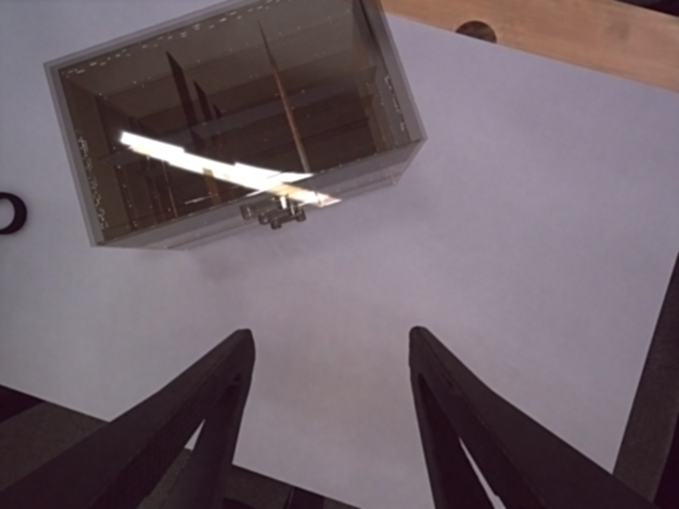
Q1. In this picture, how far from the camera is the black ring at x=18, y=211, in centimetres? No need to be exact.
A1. 27 centimetres.

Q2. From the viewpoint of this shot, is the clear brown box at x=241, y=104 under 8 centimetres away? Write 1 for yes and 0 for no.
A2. 0

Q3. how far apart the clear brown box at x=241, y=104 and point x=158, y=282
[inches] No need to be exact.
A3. 8 inches.

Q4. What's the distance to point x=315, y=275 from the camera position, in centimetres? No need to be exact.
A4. 27 centimetres.

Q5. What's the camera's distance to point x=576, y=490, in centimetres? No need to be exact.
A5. 4 centimetres.

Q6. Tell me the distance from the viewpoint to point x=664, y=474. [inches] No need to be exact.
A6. 33 inches.

